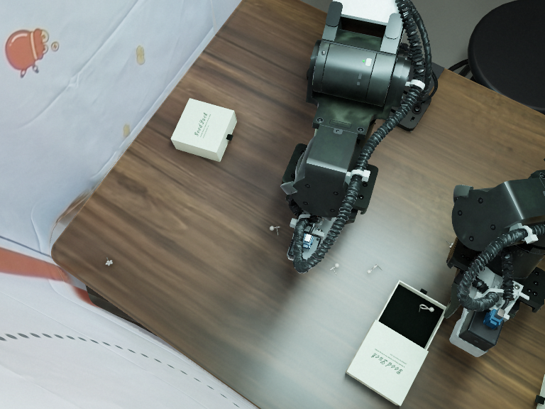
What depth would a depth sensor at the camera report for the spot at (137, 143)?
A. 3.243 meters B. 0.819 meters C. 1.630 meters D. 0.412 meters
B. 0.819 meters
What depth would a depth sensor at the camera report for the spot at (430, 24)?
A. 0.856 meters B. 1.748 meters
B. 1.748 meters
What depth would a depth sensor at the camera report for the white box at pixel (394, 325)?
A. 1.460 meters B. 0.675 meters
B. 0.675 meters
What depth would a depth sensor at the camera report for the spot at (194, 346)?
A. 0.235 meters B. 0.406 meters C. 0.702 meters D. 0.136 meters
C. 0.702 meters
